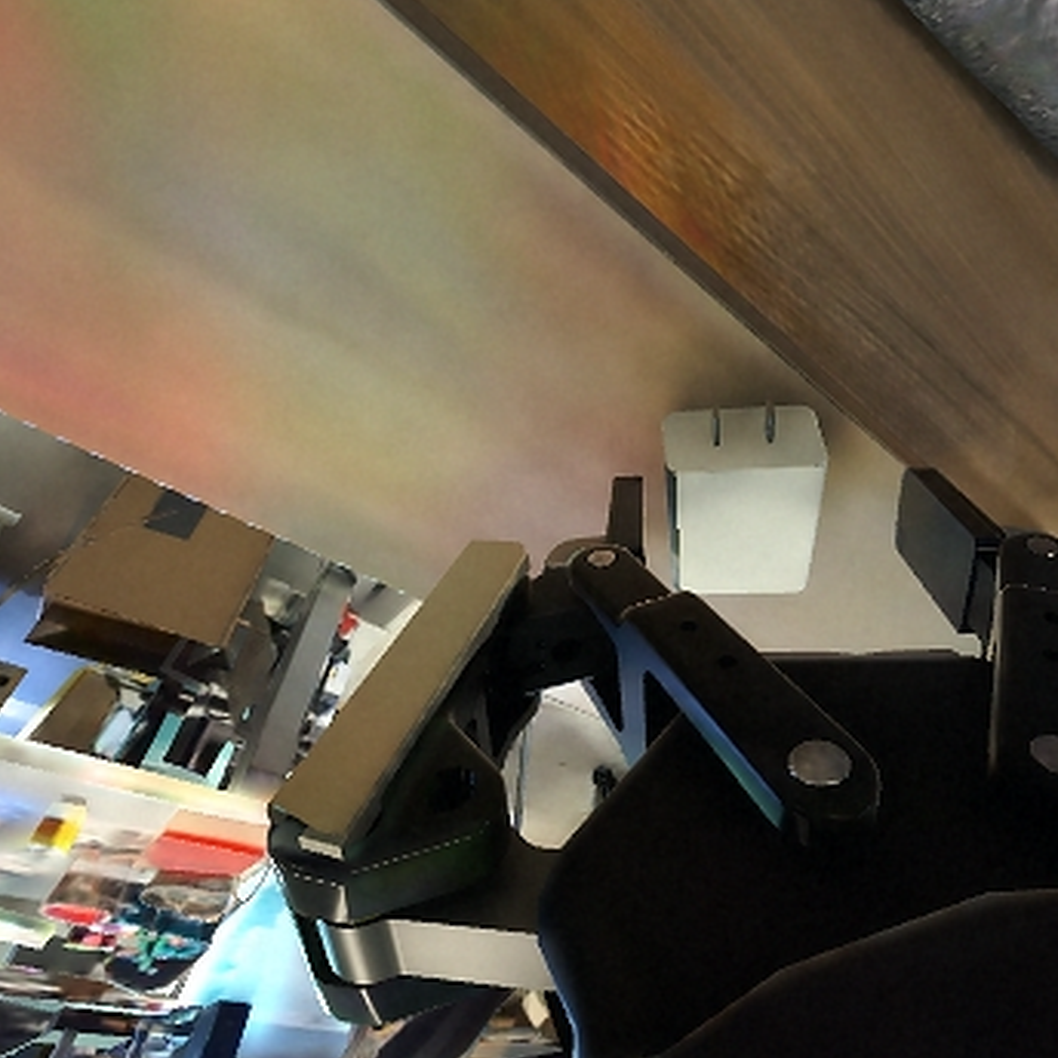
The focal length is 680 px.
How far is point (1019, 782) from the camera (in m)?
0.069
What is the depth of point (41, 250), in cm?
14.5
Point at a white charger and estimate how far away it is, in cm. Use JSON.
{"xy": [739, 469], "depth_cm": 15.7}
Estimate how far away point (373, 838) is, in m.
0.069
